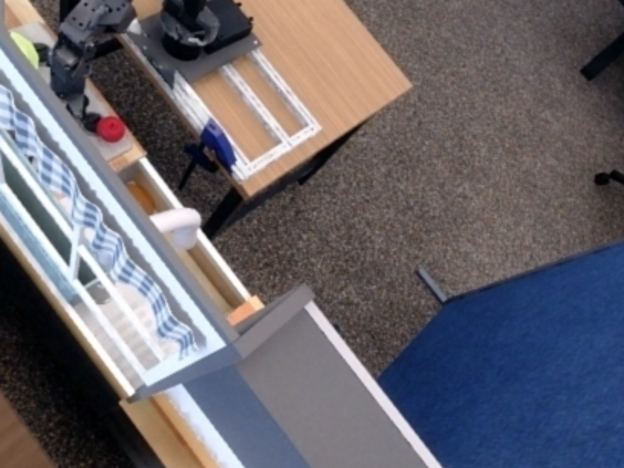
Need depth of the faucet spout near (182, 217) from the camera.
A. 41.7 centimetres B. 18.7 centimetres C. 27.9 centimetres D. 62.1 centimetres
D
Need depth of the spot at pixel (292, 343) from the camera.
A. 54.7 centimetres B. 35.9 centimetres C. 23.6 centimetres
B
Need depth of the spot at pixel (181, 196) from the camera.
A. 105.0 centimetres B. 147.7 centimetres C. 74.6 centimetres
B
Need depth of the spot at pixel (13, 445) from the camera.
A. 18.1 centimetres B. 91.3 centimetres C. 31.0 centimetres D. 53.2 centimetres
D
